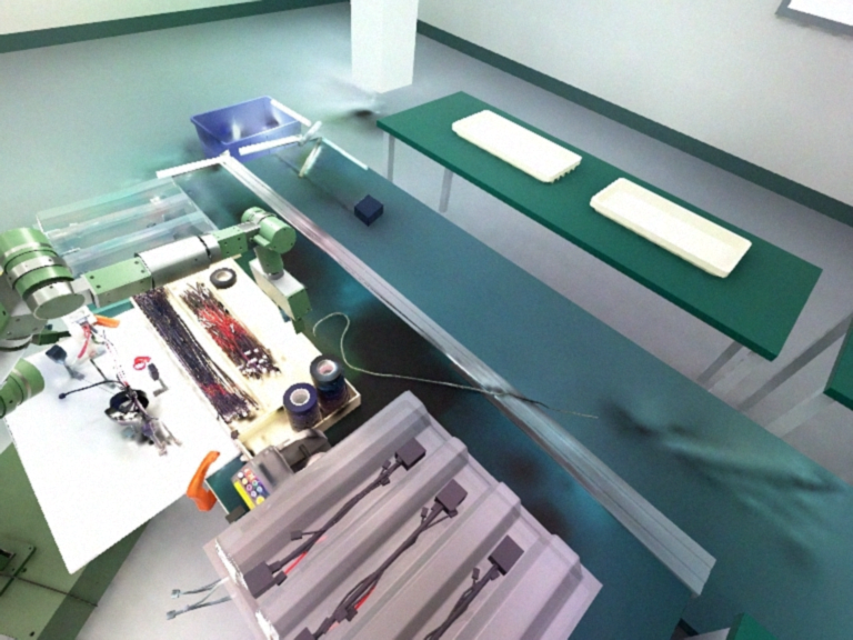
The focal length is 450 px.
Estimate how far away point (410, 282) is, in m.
1.78
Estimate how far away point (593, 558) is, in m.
1.01
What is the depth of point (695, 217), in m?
1.90
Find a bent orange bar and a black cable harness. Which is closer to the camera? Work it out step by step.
Bent orange bar: pixel (198, 491), depth: about 99.0 cm
Black cable harness: pixel (448, 498), depth: about 82.9 cm
Comparison: 82.9 < 99.0
Answer: black cable harness
